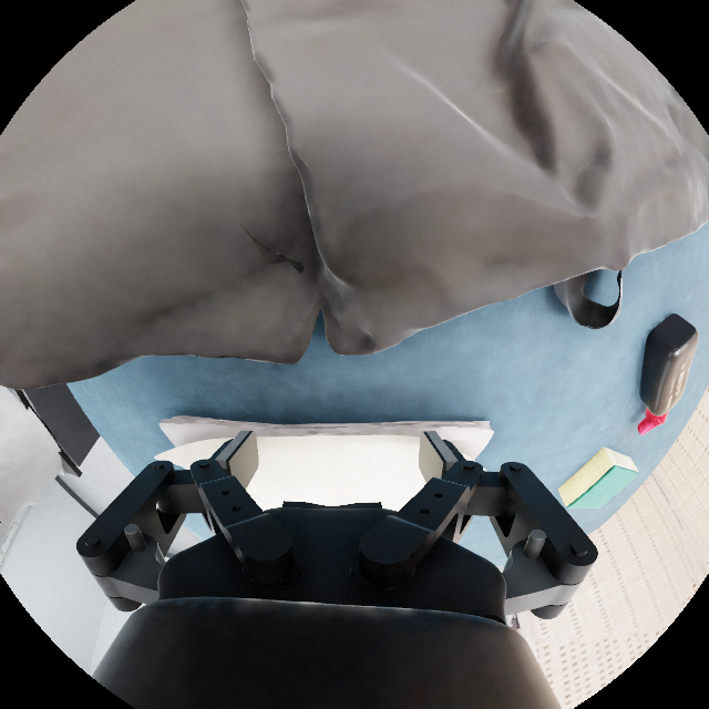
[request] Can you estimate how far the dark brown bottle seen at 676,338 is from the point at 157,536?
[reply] 29.5 cm
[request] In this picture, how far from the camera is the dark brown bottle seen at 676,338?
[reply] 10.5 cm
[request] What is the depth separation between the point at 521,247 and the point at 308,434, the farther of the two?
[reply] 7.1 cm
